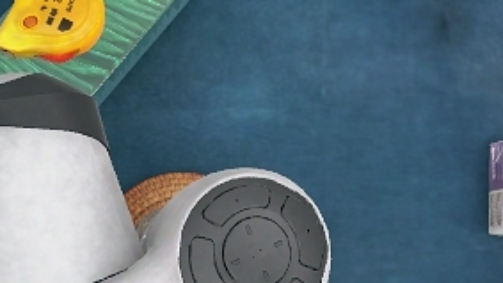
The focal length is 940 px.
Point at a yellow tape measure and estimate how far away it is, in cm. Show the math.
Position in the image: (63, 18)
Endpoints: (15, 0), (96, 40)
Size in the image = √((96 − 15)² + (40 − 0)²) = 90 px
Physical size ≈ 6.7 cm
Distance from the camera = focal length × physical size ÷ size in the image = 940 × 6.7 ÷ 90 = 70.0 cm
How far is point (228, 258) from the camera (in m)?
0.411
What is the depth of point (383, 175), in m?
0.887
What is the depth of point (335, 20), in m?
0.914
